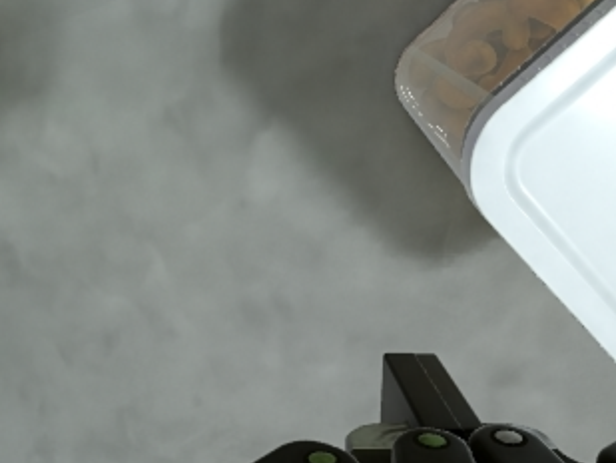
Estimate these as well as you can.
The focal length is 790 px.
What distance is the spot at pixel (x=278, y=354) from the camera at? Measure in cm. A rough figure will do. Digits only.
45
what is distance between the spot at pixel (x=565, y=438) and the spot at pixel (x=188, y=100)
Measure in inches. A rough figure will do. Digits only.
12
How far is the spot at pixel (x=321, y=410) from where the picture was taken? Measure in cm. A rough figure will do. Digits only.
46
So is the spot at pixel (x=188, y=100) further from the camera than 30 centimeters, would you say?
yep
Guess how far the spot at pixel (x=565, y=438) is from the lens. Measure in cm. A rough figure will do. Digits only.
48
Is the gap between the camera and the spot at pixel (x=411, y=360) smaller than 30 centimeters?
yep
